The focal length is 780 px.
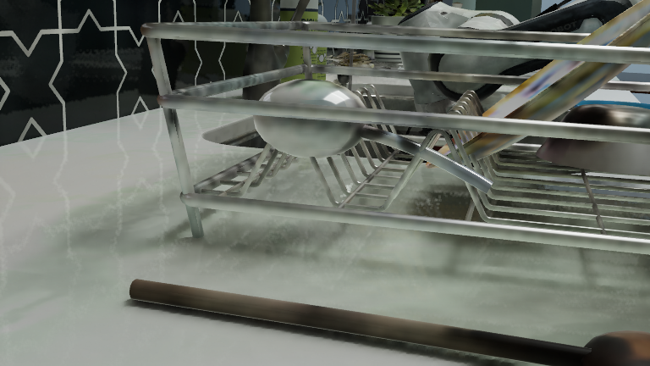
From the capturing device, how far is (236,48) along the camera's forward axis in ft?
4.173

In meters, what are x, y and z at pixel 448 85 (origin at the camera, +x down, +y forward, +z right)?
(-0.127, 1.019, 0.160)

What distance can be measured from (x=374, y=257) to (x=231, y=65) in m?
0.855

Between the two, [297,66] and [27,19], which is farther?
[27,19]

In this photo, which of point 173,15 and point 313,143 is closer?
point 313,143

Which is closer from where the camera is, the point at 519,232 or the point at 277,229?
the point at 519,232

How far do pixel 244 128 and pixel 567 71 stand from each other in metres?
0.453

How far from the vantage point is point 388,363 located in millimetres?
322

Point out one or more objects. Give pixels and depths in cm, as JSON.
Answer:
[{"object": "brown rod", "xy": [606, 351], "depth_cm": 30.6}, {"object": "silver dish rack", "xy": [430, 45], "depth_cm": 39.8}, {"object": "ladle", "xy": [311, 143], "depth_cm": 45.4}]

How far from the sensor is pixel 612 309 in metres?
0.389

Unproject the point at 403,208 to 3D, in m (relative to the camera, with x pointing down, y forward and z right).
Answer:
(0.019, 0.568, 0.057)

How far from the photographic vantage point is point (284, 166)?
1.879 ft

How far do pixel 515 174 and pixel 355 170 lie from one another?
0.143 m

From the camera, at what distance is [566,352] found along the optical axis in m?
0.312

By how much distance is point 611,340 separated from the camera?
316 mm

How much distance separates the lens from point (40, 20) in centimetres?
78.4

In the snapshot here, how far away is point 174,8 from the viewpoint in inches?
41.53

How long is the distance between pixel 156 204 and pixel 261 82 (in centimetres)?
13.1
